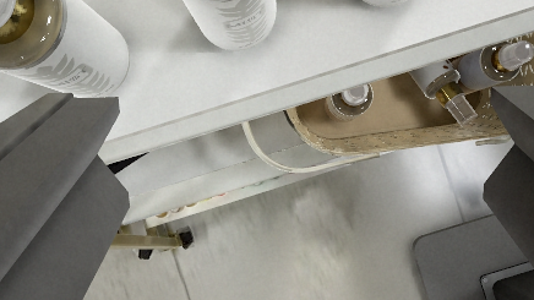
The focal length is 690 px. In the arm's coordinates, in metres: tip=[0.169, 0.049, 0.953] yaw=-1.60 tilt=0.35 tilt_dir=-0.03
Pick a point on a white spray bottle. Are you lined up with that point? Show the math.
White spray bottle: at (45, 32)
Going straight down, the gripper lands at: (286, 165)
Error right in the image ~ -0.087 m
Error up in the image ~ 0.045 m
Image right, in the arm's axes = (cos(yaw), sin(yaw)) = (cos(-1.60), sin(-1.60)) = (-0.029, -1.000)
Image up, in the arm's axes = (-sin(yaw), cos(yaw)) = (1.000, -0.029)
Move = error right * image right + error up * image up = -0.087 * (-0.029, -1.000) + 0.045 * (1.000, -0.029) = (0.048, 0.086) m
New position = tip + move = (0.169, 0.049) + (0.048, 0.086) = (0.217, 0.135) m
Length of the move = sqrt(0.048**2 + 0.086**2) = 0.098 m
Lined up (within 0.02 m)? 0.098 >= 0.02, so no
